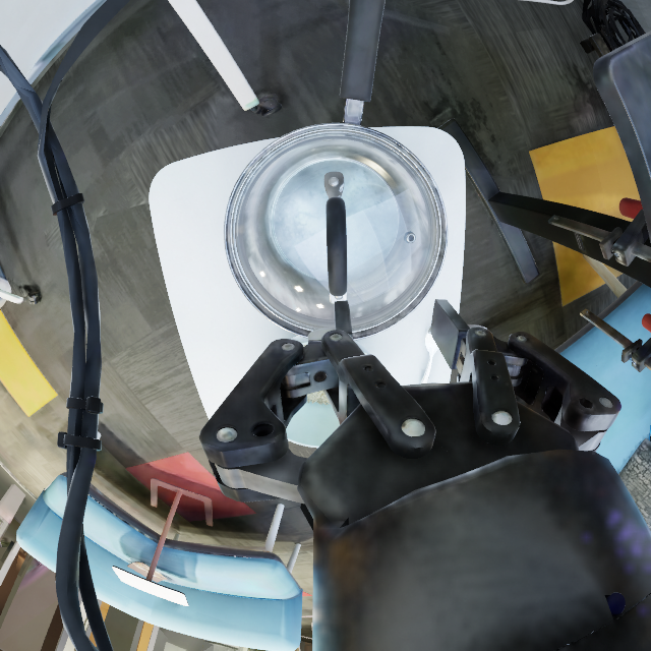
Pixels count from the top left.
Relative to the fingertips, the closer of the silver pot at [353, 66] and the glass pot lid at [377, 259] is the glass pot lid.
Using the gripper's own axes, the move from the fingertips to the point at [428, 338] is 9.2 cm right, 11.6 cm down and 17.6 cm forward.
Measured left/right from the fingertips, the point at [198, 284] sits 18.7 cm left.
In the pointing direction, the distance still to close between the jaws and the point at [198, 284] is 18.6 cm.
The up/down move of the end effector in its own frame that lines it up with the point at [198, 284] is 4.8 cm down.
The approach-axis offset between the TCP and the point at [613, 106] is 6.0 cm.
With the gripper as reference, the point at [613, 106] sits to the right.
